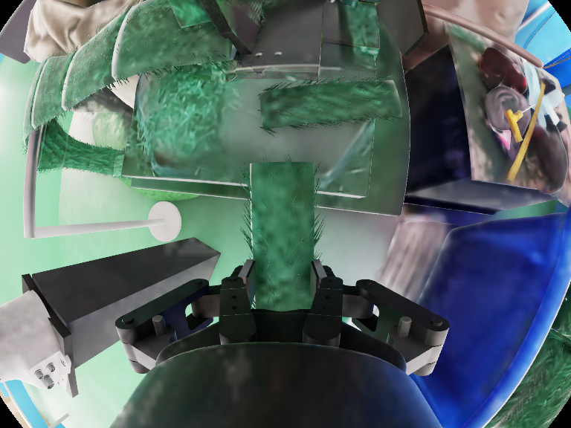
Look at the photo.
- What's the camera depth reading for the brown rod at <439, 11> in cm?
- 15.7 centimeters
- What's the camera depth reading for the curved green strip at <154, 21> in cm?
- 16.0 centimeters
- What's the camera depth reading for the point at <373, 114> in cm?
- 20.1 centimeters
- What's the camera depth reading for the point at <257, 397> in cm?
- 2.3 centimeters
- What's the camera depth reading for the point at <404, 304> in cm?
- 9.0 centimeters
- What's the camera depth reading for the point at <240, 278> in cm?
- 12.5 centimeters
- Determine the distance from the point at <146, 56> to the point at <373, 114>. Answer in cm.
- 24.2 centimeters
